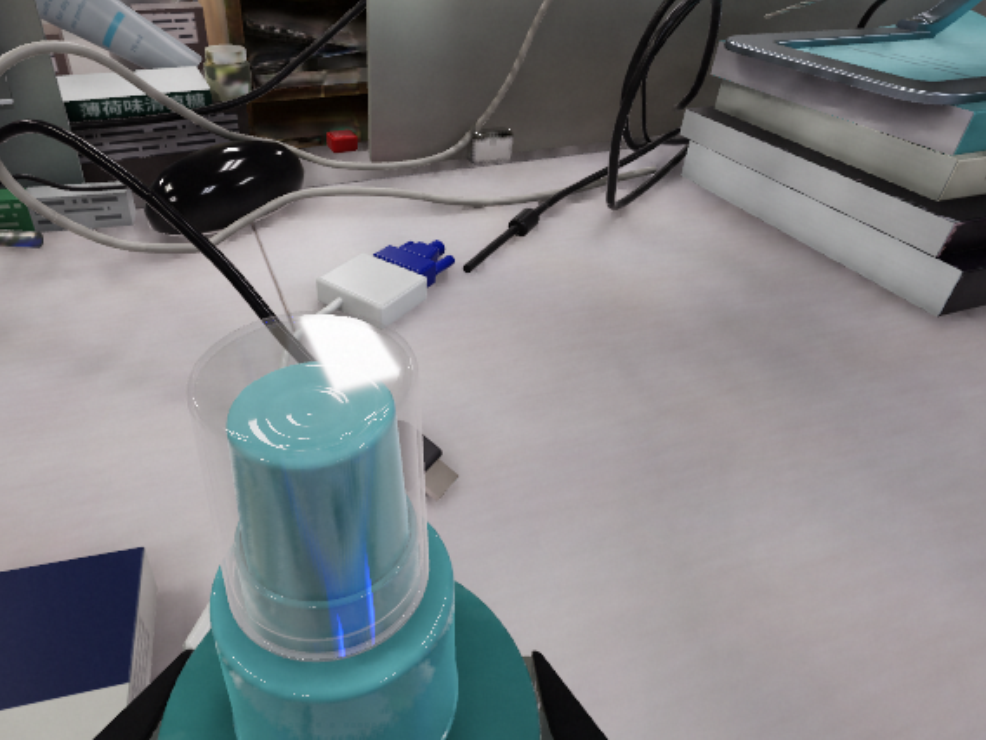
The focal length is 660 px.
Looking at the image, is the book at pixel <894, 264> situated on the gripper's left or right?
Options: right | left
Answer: right
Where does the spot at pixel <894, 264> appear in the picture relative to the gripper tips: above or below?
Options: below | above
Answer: above
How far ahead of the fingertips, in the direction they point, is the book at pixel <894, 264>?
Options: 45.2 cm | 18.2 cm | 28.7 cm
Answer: 28.7 cm
